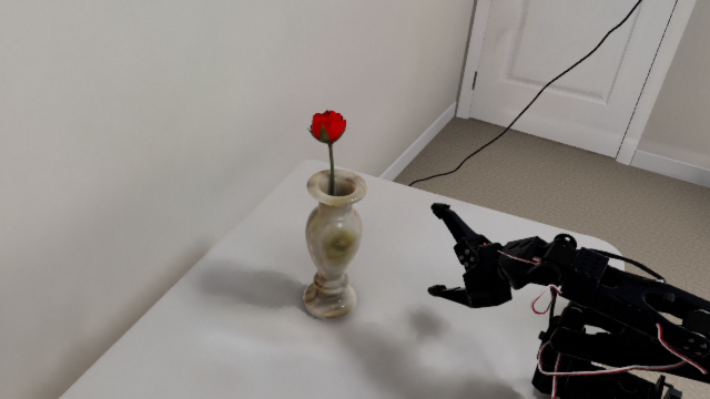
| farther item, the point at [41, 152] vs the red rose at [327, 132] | the point at [41, 152] |
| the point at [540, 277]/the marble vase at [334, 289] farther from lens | the marble vase at [334, 289] |
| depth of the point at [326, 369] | 679 millimeters |
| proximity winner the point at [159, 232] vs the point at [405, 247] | the point at [405, 247] |
